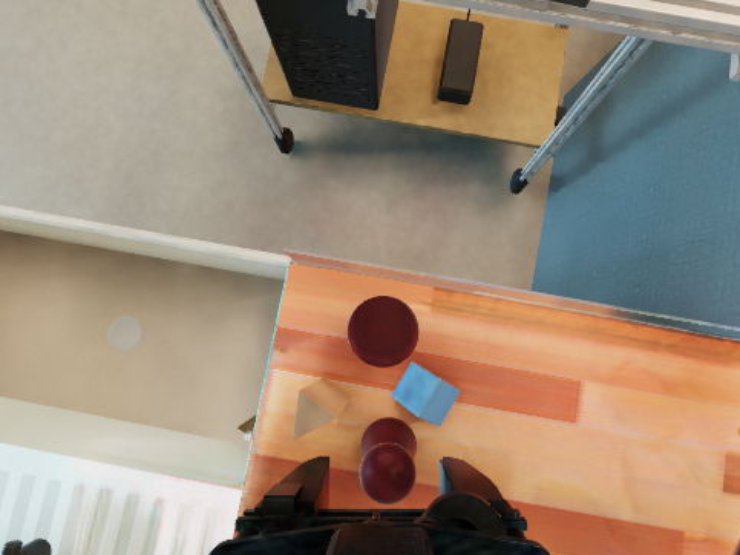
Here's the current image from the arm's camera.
In the gripper's forward direction, the gap from the tips to the dark red cylinder seen at 394,336 measures 0.027 meters.
Along the gripper's pointing direction, the blue block seen at 412,390 lies ahead of the fingertips by 0.077 meters.
To aim directly at the dark red cylinder seen at 394,336, the end effector must shift, in its own camera frame, up.
In the tool frame, the blue block seen at 412,390's up/down displacement from the approach line is 0.035 meters up.
Getting the TCP in line with the elongated wooden block seen at 330,403 takes 0.031 meters left and 0.033 meters up.
In the pointing direction, the distance still to close between the jaws and the elongated wooden block seen at 330,403 is 0.028 meters.
